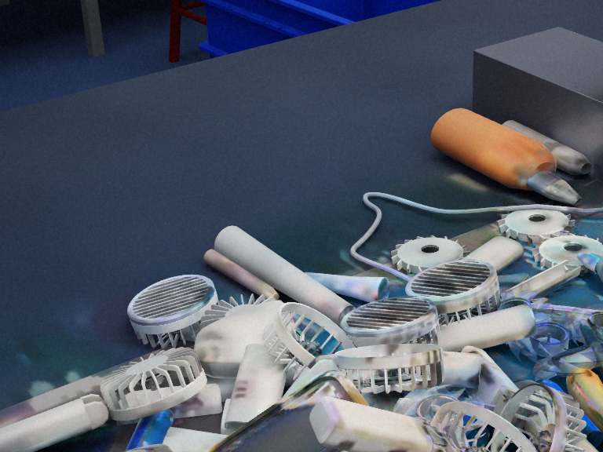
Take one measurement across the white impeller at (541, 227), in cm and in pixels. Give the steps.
Real size ≈ 5.7 cm
Edges: (499, 227), (574, 227)
Apparent size = 574 − 499 = 75 px
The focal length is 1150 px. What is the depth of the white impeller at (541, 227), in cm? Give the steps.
Depth = focal length × real size / apparent size = 1150 × 5.7 / 75 = 87.4 cm
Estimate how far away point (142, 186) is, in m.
1.001
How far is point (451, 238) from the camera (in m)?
0.887
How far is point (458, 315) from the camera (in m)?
0.769
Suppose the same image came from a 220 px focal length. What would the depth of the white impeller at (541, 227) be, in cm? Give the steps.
Depth = focal length × real size / apparent size = 220 × 5.7 / 75 = 16.7 cm
